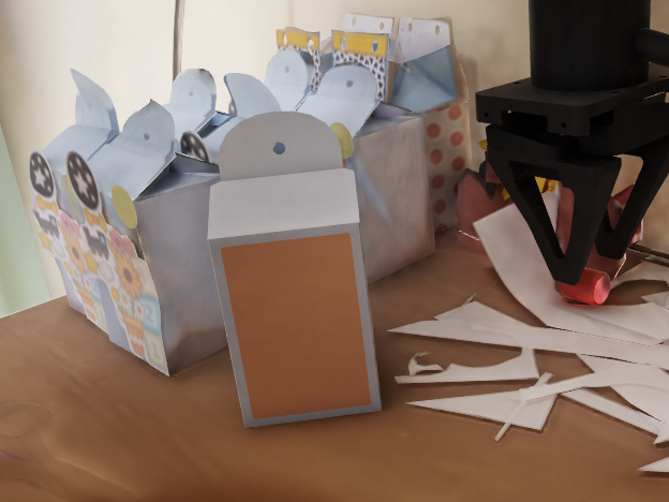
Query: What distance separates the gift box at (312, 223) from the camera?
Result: About 33.4 centimeters
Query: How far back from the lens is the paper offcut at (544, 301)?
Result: About 43.2 centimeters
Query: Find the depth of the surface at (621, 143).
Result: About 35.5 centimeters
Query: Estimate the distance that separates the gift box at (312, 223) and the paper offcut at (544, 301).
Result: About 16.2 centimeters
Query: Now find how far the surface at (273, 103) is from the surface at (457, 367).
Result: About 17.4 centimeters
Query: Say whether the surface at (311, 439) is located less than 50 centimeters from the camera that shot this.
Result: Yes
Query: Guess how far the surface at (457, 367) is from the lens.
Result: About 38.6 centimeters
